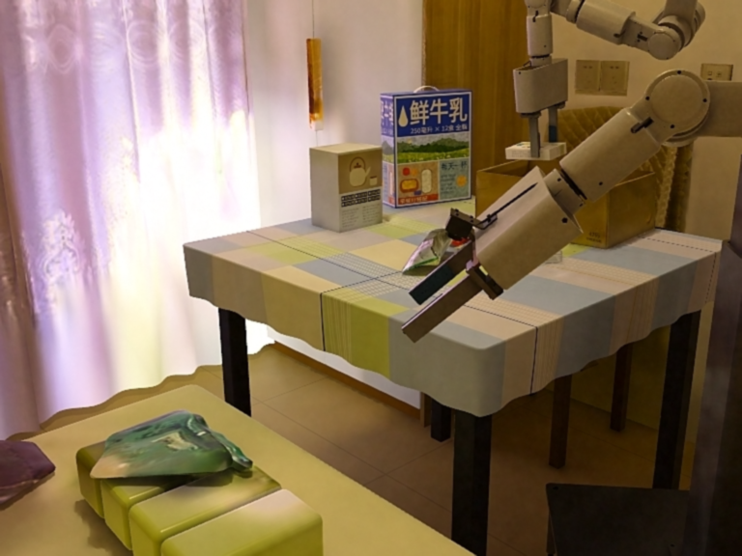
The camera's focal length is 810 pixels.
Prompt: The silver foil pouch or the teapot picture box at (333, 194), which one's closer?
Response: The silver foil pouch sits closer.

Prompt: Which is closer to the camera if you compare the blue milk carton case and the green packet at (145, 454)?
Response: The green packet is nearer.

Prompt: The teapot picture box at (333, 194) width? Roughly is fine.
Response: 17 centimeters, roughly.

